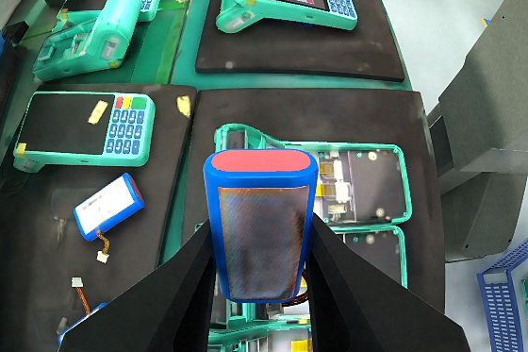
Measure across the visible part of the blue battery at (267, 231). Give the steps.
Actual span ≈ 3.4 cm
Edges: (212, 233), (310, 231)
Span in the image = √((310 - 212)² + (233 - 231)²) = 98 px
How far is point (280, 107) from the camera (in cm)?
29.4
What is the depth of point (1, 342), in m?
0.20
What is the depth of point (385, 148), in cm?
25.1
